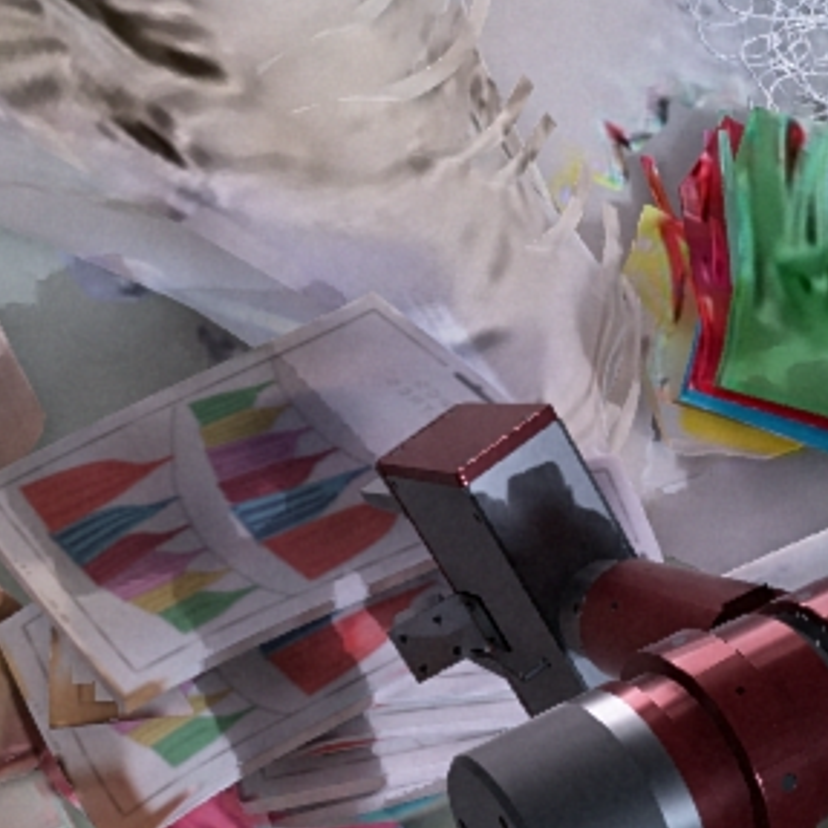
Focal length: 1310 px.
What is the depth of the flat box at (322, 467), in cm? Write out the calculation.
True span ≈ 25.8 cm
Edges: (35, 603), (495, 386)
Span in the image = √((495 - 35)² + (603 - 386)²) = 509 px
Distance from the camera = focal length · true span / span in the image = 1310 · 25.8 / 509 = 66.4 cm
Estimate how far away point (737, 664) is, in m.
0.322
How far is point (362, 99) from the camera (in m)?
0.820
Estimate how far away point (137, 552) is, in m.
0.660
